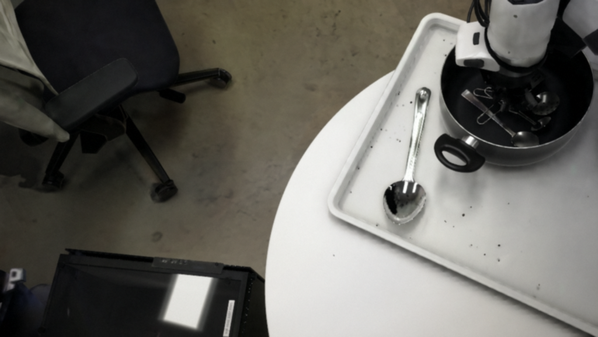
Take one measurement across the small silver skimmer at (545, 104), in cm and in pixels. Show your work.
True size ≈ 4.8 cm
Edge pixels: (541, 115), (551, 91)
Size in pixels = √((551 - 541)² + (115 - 91)²) = 26 px
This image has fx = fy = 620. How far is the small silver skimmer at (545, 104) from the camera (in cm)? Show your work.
Depth = focal length · true size / size in pixels = 620 · 4.8 / 26 = 114.5 cm
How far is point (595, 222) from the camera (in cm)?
101.4
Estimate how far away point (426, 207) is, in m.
1.074
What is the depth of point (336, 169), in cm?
113.7
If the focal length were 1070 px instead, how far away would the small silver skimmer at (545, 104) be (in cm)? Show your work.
Depth = focal length · true size / size in pixels = 1070 · 4.8 / 26 = 197.5 cm
